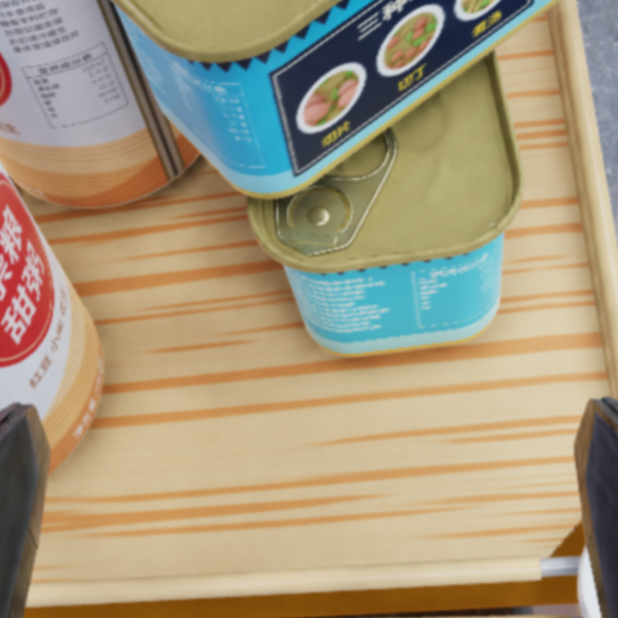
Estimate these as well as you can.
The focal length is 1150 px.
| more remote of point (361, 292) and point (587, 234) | point (587, 234) |
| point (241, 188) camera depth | 22.7 cm |
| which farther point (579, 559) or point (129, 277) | point (129, 277) |
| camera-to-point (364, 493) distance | 25.3 cm |
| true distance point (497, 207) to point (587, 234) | 5.7 cm |
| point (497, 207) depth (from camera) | 22.7 cm |
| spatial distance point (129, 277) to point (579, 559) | 12.8 cm |
